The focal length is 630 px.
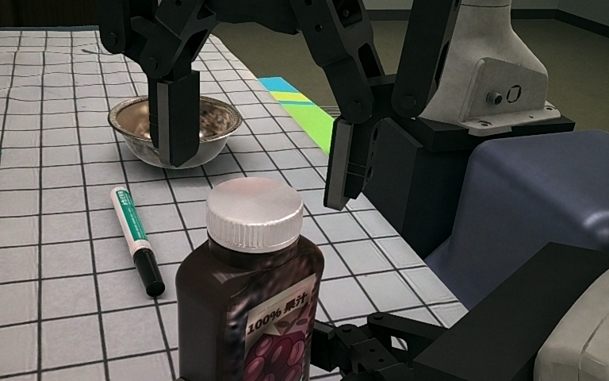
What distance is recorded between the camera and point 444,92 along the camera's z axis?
0.74m

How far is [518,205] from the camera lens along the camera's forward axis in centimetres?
63.8

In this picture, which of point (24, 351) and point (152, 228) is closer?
point (24, 351)

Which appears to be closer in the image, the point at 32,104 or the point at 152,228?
the point at 152,228

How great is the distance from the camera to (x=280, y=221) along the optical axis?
25.2 centimetres

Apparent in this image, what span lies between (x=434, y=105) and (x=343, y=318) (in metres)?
0.38

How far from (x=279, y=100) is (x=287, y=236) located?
0.95 meters

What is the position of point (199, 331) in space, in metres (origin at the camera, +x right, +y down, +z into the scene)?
(-0.045, 0.060, 0.269)

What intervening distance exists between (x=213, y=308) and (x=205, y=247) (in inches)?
1.17

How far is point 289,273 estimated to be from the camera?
271 millimetres

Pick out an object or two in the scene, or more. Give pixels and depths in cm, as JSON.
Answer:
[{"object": "black marker cap", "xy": [143, 259], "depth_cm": 46.8}, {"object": "green marker", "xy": [121, 210], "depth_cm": 52.8}, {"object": "dark juice bottle", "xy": [272, 334], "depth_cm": 28.1}]

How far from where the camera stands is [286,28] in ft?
0.72

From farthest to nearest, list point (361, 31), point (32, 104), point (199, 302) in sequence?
point (32, 104), point (199, 302), point (361, 31)

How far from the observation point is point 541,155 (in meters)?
0.67

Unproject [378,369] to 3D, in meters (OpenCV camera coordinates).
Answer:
(0.032, 0.077, 0.269)

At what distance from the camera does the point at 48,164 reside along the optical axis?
622 millimetres

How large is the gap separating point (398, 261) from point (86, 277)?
24.6 centimetres

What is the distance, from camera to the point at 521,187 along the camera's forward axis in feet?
2.09
